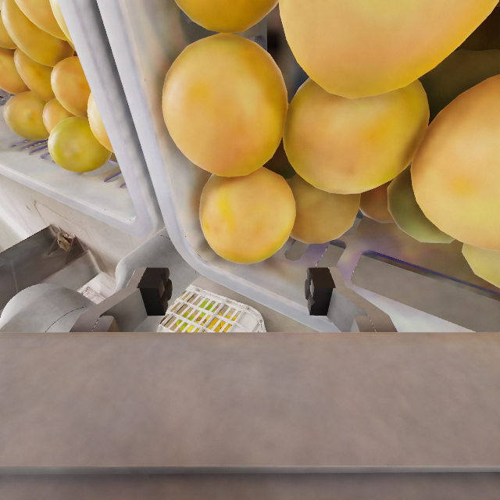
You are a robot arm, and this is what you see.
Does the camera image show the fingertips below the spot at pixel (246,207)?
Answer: yes
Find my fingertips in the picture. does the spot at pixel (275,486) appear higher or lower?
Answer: lower
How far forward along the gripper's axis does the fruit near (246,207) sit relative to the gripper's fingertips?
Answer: 31mm
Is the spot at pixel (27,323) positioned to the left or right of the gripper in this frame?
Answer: left
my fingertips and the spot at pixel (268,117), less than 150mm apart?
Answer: yes
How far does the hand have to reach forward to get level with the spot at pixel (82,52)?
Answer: 57mm
